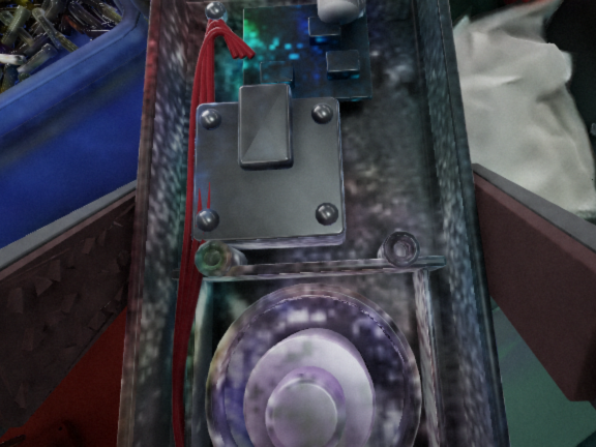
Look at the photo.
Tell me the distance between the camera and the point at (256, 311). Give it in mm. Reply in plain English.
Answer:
The estimated depth of the point at (256, 311) from the camera is 78 mm.
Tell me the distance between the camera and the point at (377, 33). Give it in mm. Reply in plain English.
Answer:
The estimated depth of the point at (377, 33) from the camera is 103 mm.
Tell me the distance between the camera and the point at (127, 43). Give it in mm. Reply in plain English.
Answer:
The estimated depth of the point at (127, 43) from the camera is 303 mm.
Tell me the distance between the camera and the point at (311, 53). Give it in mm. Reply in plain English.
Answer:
The estimated depth of the point at (311, 53) from the camera is 92 mm.
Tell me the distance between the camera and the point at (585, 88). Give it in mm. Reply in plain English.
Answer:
The estimated depth of the point at (585, 88) from the camera is 223 mm.
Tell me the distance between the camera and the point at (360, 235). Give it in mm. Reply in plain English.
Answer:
The estimated depth of the point at (360, 235) from the camera is 91 mm.
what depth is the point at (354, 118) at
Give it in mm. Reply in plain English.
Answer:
From where the picture was taken, the point at (354, 118) is about 98 mm away.
